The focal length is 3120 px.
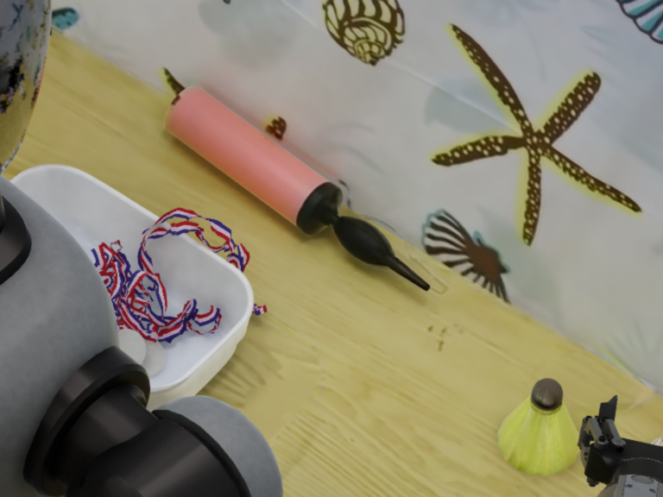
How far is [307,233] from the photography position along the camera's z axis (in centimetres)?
274.7

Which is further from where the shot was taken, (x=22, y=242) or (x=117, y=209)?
(x=117, y=209)

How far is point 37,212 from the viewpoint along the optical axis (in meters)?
1.987

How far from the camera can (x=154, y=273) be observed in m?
2.714

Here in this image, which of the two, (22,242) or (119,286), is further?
(119,286)

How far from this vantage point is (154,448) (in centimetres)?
191.9

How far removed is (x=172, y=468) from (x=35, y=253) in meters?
0.167

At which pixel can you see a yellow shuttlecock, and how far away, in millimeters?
[549,424], 2593 millimeters

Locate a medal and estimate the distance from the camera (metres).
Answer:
(174, 322), 2.664 metres

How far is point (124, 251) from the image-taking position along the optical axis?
2.723 metres

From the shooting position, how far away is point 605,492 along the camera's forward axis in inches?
89.37

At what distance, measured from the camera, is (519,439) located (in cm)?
261.1

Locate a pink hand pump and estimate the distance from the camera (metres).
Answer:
(303, 202), 2.732 metres

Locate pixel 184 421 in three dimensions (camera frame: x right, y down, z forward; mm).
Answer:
(-91, 107, 1939)

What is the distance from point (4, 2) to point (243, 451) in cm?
33.5

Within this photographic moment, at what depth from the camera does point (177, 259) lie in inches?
105.72

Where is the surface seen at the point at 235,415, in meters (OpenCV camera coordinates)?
(-0.060, 0.104, 1.945)

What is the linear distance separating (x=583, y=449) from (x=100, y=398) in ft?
1.851

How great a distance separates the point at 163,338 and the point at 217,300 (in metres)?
0.059
